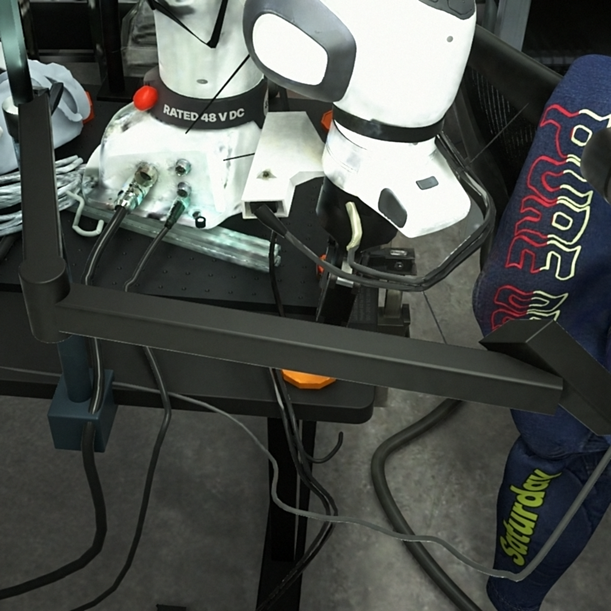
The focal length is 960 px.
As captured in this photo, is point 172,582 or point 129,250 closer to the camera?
point 129,250

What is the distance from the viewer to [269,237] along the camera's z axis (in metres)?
1.109

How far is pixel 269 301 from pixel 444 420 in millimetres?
957

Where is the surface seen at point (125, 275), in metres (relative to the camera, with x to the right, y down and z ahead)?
(-0.198, -0.033, 1.053)

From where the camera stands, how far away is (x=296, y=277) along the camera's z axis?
3.475ft

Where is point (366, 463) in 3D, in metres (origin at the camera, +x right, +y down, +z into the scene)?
(0.116, 0.300, 1.819)

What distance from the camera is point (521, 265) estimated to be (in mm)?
1013

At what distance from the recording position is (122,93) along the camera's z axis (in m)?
1.337

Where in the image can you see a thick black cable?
(88,457)

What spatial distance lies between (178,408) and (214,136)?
289 millimetres

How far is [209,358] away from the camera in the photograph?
983mm

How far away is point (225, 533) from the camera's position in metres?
1.697

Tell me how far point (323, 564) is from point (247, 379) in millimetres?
793

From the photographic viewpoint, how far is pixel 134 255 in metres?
1.078

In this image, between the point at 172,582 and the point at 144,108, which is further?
the point at 172,582

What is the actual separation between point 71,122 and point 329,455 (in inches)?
21.73

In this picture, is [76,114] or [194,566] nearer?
[76,114]

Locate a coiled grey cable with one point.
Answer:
(61, 167)

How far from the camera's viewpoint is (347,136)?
75.5 cm
